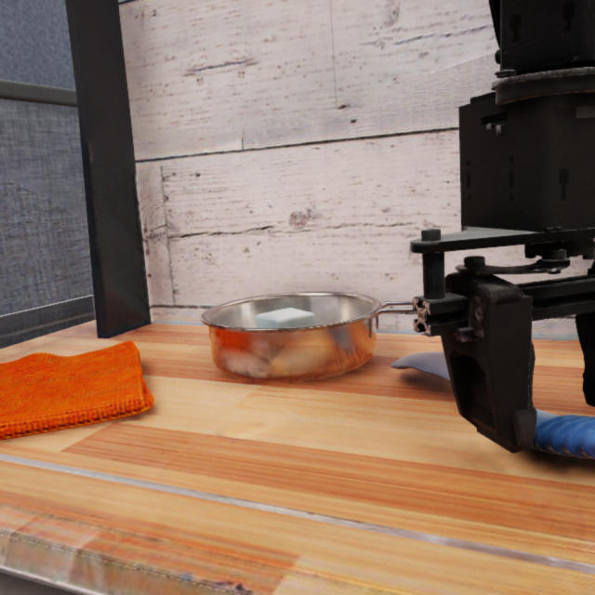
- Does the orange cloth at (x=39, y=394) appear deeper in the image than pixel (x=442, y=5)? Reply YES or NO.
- NO
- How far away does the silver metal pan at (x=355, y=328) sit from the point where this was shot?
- 30.9 centimetres
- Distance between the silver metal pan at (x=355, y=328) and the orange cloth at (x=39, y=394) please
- 15.4 centimetres
